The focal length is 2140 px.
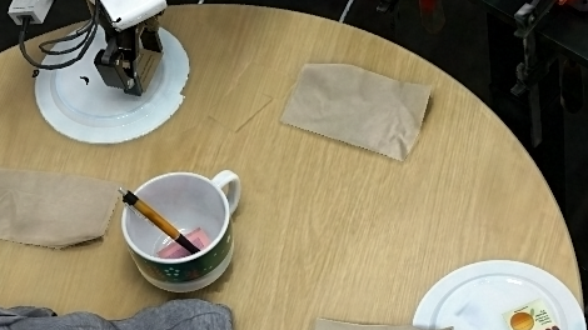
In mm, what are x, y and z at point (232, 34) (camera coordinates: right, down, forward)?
(-75, -158, 2588)

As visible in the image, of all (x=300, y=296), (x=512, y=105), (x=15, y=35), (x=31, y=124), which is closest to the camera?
(x=300, y=296)

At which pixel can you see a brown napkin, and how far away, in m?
(13, 214), 2.463 m

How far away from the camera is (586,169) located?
129.57 inches

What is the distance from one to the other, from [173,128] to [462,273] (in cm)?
40.1

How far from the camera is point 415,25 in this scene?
348.9cm

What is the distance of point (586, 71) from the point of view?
3.398m

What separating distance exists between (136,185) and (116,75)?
5.24 inches

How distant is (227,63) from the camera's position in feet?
8.409

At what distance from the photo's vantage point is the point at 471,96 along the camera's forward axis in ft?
8.183

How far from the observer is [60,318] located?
227.2cm

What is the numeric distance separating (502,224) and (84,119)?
0.514 m

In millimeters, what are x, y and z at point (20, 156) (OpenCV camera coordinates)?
(-322, -10, 2515)

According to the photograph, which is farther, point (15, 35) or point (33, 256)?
point (15, 35)

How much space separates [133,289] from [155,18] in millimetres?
338

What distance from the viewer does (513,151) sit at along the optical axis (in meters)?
2.443

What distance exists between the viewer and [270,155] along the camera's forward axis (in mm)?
2477

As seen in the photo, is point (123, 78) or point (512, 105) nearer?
point (123, 78)
